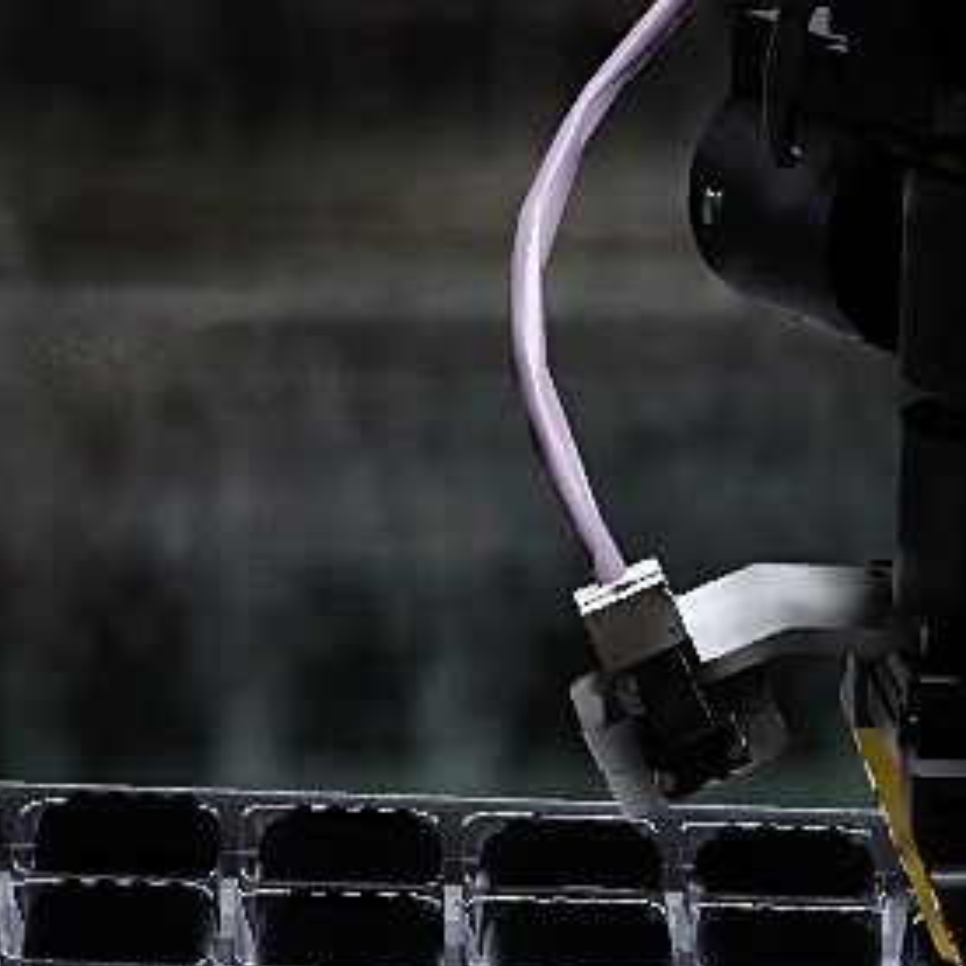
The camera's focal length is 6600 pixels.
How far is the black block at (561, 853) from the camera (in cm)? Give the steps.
Real span ≈ 4.9 cm
Edges: (480, 851), (661, 856)
Span in the image = √((661 - 480)² + (856 - 851)²) = 181 px
Depth = focal length × real span / span in the image = 6600 × 4.9 / 181 = 178.7 cm
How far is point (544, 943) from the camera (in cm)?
173.5
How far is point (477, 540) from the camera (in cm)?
183.9
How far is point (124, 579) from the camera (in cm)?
182.8
